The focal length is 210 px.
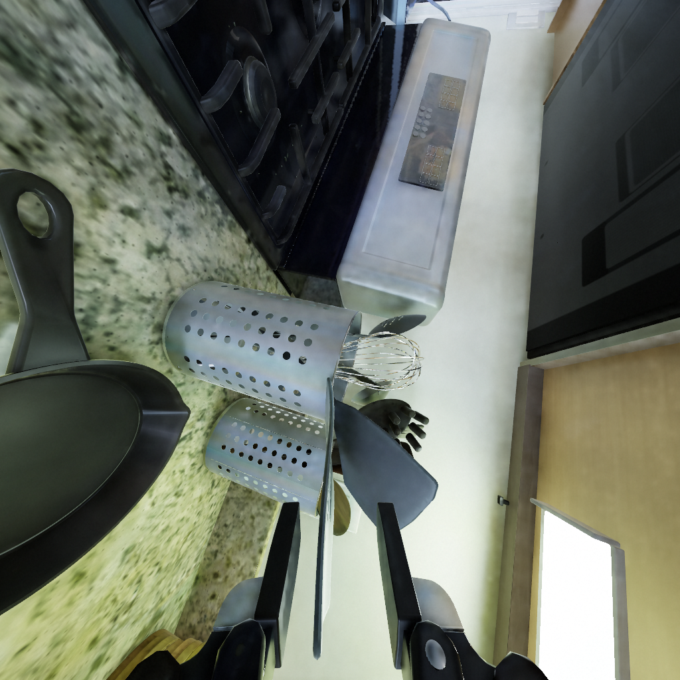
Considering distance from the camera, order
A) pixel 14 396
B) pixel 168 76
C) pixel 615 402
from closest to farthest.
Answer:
pixel 14 396 < pixel 168 76 < pixel 615 402

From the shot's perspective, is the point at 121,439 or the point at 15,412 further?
the point at 121,439

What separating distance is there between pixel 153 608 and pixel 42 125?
522mm

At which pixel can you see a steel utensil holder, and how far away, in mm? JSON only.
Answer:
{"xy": [237, 430], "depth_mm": 304}

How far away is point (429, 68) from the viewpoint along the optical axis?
46.5 cm

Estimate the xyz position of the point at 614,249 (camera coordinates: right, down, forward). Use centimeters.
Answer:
(37.6, -12.4, 28.8)

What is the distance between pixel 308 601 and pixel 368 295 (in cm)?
51.4

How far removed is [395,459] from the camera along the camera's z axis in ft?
0.600

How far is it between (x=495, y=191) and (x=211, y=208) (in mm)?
667

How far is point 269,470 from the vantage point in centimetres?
28.1

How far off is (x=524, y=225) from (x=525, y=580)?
2.205ft

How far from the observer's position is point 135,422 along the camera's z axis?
0.660 feet

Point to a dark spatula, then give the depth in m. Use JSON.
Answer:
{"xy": [371, 465], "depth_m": 0.193}

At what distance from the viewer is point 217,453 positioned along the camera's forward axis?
0.297 m

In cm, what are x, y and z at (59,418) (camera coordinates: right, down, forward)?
(-20.1, 5.6, 15.0)

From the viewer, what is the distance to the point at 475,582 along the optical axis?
32.8 cm

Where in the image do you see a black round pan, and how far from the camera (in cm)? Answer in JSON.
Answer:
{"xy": [58, 482], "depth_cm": 15.8}

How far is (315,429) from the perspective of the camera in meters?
0.317

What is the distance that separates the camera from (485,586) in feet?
1.067

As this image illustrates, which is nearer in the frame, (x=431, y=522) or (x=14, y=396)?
(x=14, y=396)
